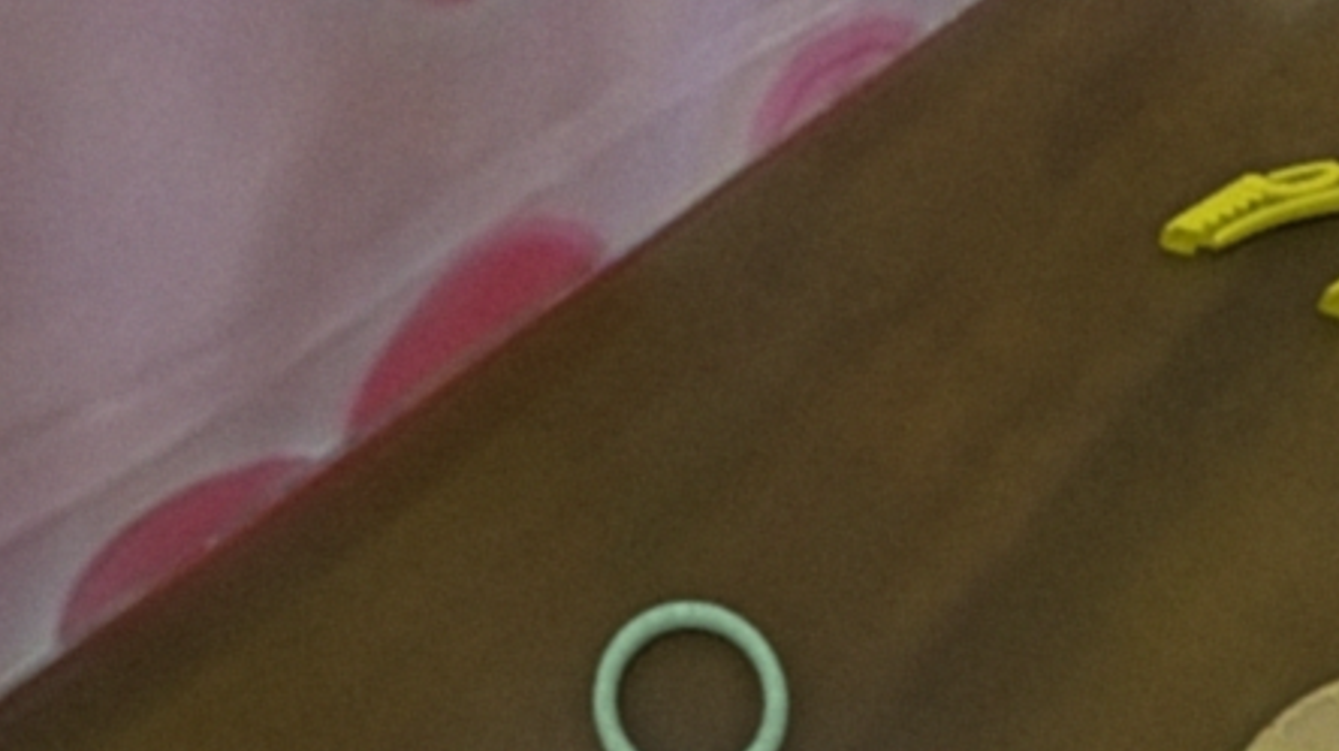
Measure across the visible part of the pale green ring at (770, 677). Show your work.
True size ~ 4.0 cm
Edges: (594, 704), (787, 704)
Size in the image = 787 - 594 = 193 px
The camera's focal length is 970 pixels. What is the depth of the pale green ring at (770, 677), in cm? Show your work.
Depth = focal length * true size / size in the image = 970 * 4.0 / 193 = 20.1 cm
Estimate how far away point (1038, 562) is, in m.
0.23
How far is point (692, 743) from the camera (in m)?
0.20
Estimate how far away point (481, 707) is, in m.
0.21
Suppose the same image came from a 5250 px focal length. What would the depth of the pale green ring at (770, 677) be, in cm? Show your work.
Depth = focal length * true size / size in the image = 5250 * 4.0 / 193 = 108.8 cm
